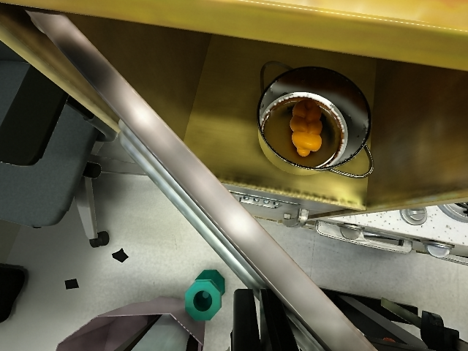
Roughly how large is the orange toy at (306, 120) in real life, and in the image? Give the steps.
Real span ≈ 7.7 cm
Opposite edges: (306, 99), (306, 155)
Span in pixels = 155 - 99 = 56 px
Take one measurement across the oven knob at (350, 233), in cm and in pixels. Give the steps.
Real span ≈ 4.3 cm
Opposite edges: (340, 232), (359, 235)
Span in pixels = √((359 - 340)² + (235 - 232)²) = 19 px
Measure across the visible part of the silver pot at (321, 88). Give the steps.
Real span ≈ 13.2 cm
Opposite edges: (256, 116), (371, 122)
Span in pixels = √((371 - 256)² + (122 - 116)²) = 115 px
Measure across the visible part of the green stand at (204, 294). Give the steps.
Real span ≈ 12.3 cm
Opposite edges: (193, 283), (220, 308)
Span in pixels = √((220 - 193)² + (308 - 283)²) = 37 px
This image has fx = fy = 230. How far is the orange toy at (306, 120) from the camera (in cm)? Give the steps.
Depth = focal length · real span / span in pixels = 230 · 7.7 / 56 = 31.6 cm
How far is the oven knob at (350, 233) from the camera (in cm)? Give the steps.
Depth = focal length · real span / span in pixels = 230 · 4.3 / 19 = 52.1 cm
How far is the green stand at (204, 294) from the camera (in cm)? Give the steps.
Depth = focal length · real span / span in pixels = 230 · 12.3 / 37 = 76.5 cm
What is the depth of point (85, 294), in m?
0.976
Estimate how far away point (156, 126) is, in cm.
6.6
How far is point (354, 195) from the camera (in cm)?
30.1
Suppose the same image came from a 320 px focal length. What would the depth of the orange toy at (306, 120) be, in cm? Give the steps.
Depth = focal length · real span / span in pixels = 320 · 7.7 / 56 = 44.0 cm
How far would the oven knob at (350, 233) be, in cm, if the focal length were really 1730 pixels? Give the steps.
Depth = focal length · real span / span in pixels = 1730 · 4.3 / 19 = 391.5 cm
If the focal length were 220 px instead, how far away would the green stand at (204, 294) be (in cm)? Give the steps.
Depth = focal length · real span / span in pixels = 220 · 12.3 / 37 = 73.1 cm
